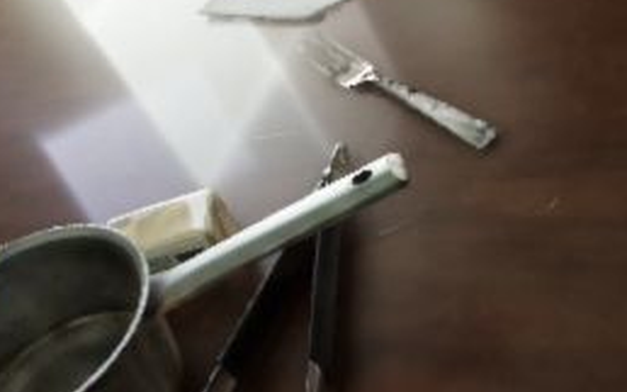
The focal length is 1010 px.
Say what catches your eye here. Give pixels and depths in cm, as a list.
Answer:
- silver utensil [351, 76]: 73.2 cm
- pot [105, 349]: 63.1 cm

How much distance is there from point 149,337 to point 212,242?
0.10 metres

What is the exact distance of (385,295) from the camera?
57.3 cm

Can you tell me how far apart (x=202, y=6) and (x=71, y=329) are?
1.236 feet

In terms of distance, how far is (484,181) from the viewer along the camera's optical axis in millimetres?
601

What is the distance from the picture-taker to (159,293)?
54.1 centimetres

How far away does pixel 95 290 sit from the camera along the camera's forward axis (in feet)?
2.07

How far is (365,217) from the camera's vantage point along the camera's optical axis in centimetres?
62.5

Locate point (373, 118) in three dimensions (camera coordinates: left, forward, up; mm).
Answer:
(-41, 691, 53)

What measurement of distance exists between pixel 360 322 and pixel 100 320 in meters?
0.18

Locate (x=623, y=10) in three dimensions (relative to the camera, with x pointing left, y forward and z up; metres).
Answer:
(-0.202, 0.652, 0.120)

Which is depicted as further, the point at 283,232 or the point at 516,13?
the point at 516,13

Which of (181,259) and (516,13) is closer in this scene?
(181,259)

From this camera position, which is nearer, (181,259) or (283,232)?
(283,232)

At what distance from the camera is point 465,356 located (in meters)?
0.52

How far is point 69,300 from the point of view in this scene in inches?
25.10

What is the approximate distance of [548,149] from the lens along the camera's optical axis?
0.59 m

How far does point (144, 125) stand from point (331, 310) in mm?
313
